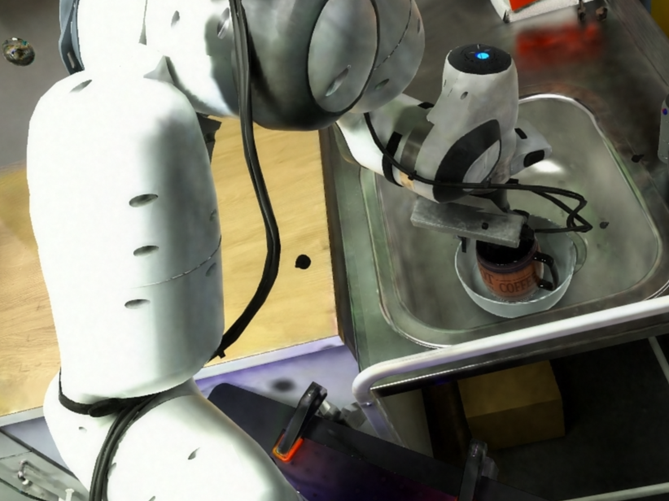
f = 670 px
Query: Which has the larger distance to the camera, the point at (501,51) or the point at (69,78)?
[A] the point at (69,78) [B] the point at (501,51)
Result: [B] the point at (501,51)
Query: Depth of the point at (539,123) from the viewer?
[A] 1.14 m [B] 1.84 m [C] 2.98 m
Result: [A] 1.14 m
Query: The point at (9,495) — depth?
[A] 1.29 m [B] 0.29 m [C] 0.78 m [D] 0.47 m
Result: [A] 1.29 m
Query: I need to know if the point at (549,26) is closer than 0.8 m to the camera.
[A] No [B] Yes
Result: [A] No
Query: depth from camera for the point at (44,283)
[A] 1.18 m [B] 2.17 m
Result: [A] 1.18 m
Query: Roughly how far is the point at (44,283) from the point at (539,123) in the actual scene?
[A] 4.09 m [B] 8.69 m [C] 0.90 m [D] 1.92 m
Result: [C] 0.90 m
